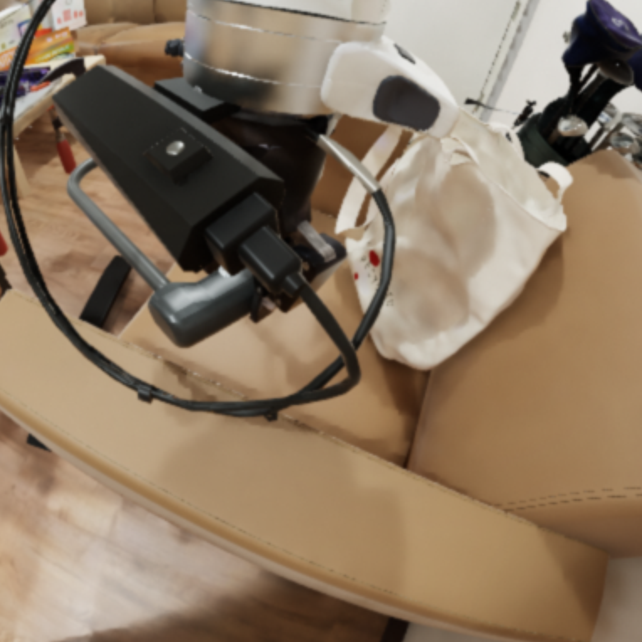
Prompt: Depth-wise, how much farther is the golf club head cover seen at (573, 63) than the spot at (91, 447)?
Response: Approximately 7.9 in

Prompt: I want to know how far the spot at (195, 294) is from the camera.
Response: Approximately 10.6 in

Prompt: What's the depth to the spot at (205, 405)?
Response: Approximately 7.7 in

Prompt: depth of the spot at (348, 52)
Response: Approximately 5.3 in

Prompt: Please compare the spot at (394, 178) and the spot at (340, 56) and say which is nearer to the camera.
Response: The spot at (340, 56)

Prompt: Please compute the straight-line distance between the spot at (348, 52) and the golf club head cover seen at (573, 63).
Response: Approximately 23.0 in

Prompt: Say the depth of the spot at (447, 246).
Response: Approximately 19.2 in

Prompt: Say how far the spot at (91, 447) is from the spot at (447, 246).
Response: Approximately 17.7 in

